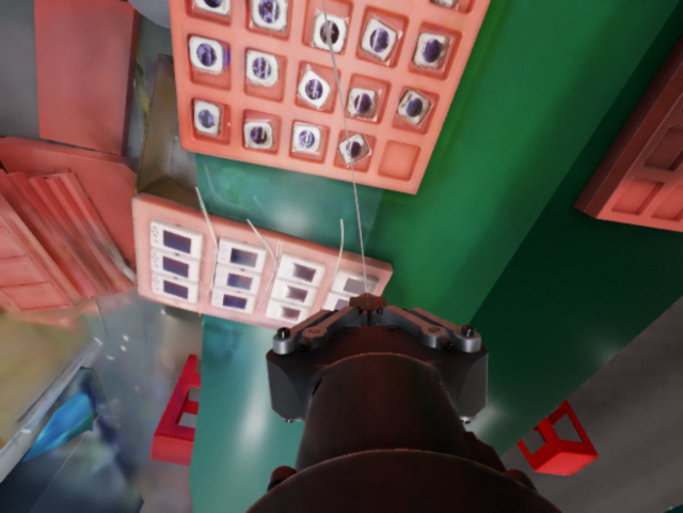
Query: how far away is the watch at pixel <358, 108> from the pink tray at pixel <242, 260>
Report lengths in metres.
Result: 0.328 meters
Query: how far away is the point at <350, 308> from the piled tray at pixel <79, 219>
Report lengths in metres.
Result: 1.500 meters
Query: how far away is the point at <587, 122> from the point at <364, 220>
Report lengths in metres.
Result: 0.390 meters
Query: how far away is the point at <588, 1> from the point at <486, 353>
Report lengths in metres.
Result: 0.533 meters
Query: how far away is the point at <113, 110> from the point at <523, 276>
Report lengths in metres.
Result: 1.473 meters
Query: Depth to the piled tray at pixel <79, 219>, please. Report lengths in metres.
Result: 1.166 meters
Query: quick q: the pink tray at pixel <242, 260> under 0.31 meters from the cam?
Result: No
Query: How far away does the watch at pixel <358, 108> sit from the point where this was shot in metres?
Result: 0.416 meters
